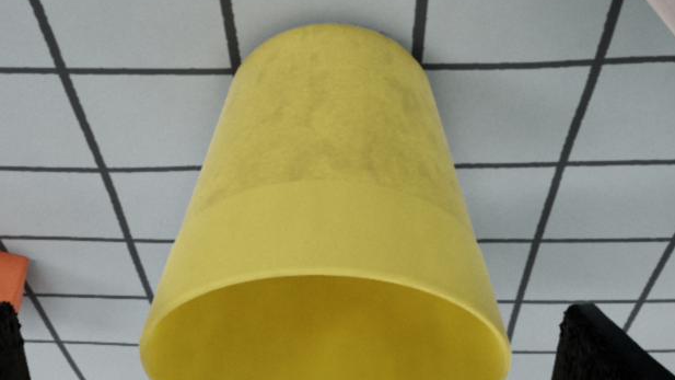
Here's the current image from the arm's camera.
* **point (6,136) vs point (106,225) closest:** point (6,136)
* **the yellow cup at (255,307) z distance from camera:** 7.7 in
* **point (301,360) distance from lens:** 7.6 in
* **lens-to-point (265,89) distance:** 6.7 in
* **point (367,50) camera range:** 7.0 in
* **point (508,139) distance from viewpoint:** 8.6 in
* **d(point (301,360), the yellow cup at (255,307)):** 0.7 in
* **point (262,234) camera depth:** 5.3 in
